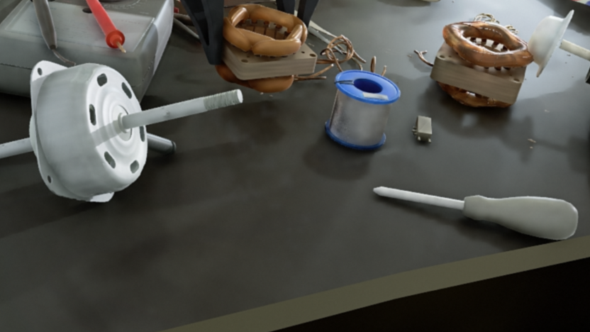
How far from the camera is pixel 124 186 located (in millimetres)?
462

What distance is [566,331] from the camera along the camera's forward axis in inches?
26.52

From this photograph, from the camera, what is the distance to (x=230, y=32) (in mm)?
582

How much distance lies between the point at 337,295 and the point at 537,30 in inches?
13.28

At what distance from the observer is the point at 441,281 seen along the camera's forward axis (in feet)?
1.665

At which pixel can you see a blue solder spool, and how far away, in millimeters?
(359, 124), 587 millimeters

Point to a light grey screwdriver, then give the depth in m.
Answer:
(556,220), 0.526 m

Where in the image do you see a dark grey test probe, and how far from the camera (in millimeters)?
(47, 27), 545 millimeters

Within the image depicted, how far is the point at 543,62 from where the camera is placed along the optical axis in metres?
0.676

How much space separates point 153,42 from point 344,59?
6.97 inches

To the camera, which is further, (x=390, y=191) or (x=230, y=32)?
(x=230, y=32)

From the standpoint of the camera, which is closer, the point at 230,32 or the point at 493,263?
the point at 493,263

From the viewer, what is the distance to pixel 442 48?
2.298 feet

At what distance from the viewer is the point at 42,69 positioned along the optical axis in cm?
44.5

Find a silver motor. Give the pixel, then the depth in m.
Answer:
[86,142], 0.427 m

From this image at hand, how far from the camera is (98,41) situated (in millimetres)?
563

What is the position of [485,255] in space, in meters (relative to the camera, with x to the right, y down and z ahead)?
(0.122, 0.057, 0.514)

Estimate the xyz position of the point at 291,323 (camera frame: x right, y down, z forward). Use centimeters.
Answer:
(-0.2, 8.9, 45.6)

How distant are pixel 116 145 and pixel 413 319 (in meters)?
0.235

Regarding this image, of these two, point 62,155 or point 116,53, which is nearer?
point 62,155

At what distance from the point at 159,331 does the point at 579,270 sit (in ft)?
1.190

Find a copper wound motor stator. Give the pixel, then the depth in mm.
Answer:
(250, 42), 582 mm
